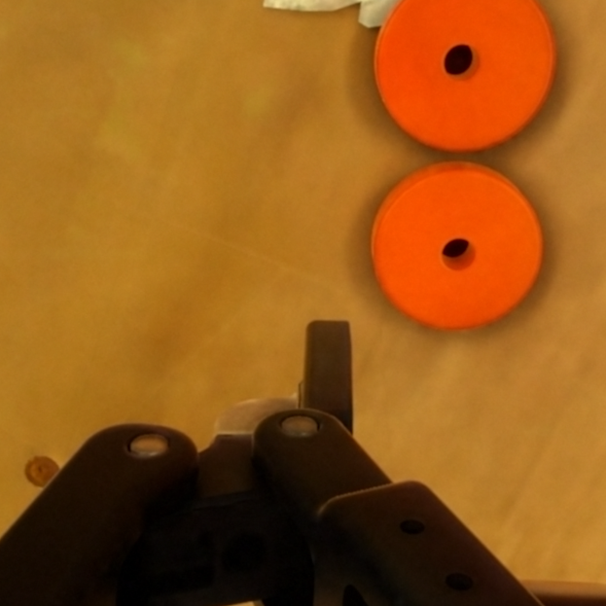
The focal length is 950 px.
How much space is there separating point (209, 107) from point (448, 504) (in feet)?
0.376

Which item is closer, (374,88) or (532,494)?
(374,88)

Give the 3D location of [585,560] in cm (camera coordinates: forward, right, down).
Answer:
(24.7, 7.2, 6.6)

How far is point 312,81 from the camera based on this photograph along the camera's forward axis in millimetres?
207

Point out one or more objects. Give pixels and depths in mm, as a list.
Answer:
- orange ring (403, 232): 207 mm

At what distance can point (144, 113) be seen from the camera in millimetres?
210

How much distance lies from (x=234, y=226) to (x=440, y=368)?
0.060 m

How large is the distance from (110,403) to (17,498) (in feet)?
0.122

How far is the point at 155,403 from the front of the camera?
0.235 meters

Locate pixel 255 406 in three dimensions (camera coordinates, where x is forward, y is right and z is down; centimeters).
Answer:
(13.7, -0.7, 1.5)

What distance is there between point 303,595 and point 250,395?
0.111m

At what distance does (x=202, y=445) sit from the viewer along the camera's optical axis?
0.238 metres

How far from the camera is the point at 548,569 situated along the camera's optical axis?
0.813ft

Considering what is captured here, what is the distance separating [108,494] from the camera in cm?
10.5

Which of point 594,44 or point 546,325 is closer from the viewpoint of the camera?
point 594,44

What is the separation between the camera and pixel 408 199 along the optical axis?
20.4cm

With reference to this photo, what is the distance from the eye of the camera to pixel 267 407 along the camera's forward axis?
13.6cm
